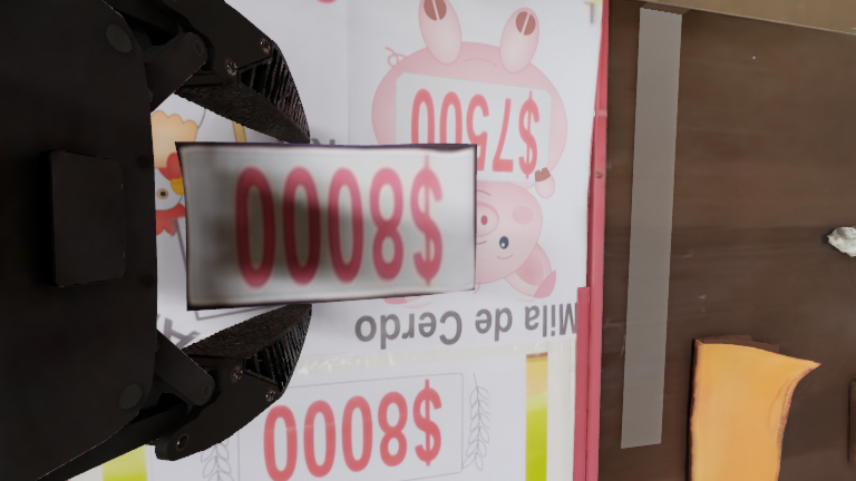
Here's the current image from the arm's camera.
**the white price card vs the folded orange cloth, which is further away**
The folded orange cloth is further.

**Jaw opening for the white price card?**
Maybe 8.4 centimetres.

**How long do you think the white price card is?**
I'd put the white price card at 15.2 centimetres.

